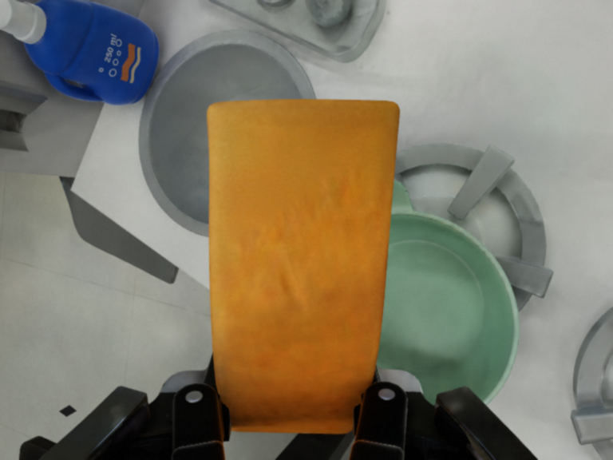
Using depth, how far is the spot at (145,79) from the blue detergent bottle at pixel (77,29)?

7.3 cm

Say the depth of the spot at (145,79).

41.2 cm

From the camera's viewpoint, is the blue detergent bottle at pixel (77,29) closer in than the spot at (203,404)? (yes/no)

no

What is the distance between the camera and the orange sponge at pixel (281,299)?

13.9 cm

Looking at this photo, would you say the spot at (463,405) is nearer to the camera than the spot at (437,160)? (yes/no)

yes

